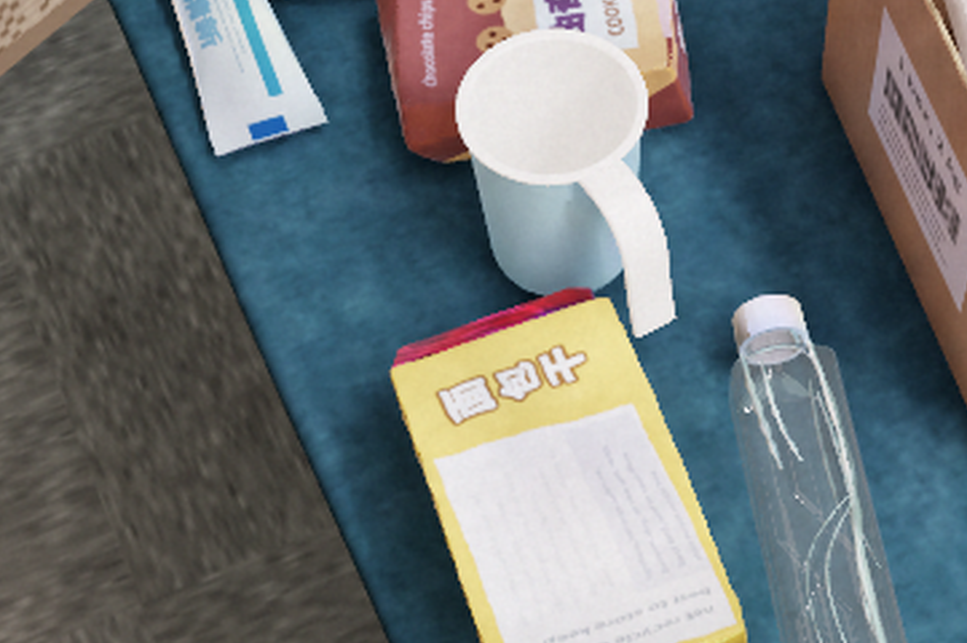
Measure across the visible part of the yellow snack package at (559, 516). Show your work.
True span ~ 9.8 cm
Opposite edges: (453, 555), (685, 471)
Apparent span = sqrt((685 - 453)**2 + (555 - 471)**2) = 247 px
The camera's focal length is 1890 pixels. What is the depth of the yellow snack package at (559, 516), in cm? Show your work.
Distance = focal length * true span / apparent span = 1890 * 9.8 / 247 = 75.0 cm
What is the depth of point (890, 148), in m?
0.837
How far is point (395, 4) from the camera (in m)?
0.898
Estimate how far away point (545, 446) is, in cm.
76.1
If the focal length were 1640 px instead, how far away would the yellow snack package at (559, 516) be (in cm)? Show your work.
Distance = focal length * true span / apparent span = 1640 * 9.8 / 247 = 65.1 cm
